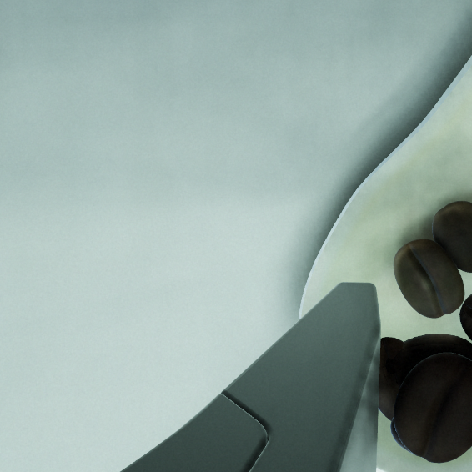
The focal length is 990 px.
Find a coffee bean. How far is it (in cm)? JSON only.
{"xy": [448, 429], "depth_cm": 10.3}
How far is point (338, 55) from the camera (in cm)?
12.8
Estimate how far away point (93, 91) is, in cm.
13.0
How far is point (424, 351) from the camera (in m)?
0.105
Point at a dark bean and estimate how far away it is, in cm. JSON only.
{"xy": [464, 221], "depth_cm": 12.3}
